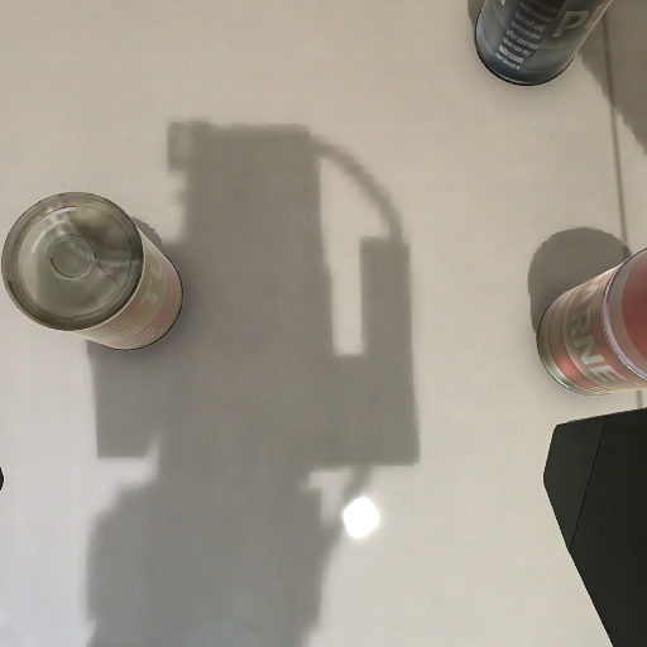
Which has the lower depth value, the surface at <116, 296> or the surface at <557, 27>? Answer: surface at <116, 296>
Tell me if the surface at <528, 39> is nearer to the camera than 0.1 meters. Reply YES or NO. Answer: NO.
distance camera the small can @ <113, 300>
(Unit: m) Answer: 0.263
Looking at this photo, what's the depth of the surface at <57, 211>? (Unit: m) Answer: 0.268
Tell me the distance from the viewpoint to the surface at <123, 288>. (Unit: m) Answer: 0.263
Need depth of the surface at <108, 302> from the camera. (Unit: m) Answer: 0.263
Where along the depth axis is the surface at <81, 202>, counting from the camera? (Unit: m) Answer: 0.269
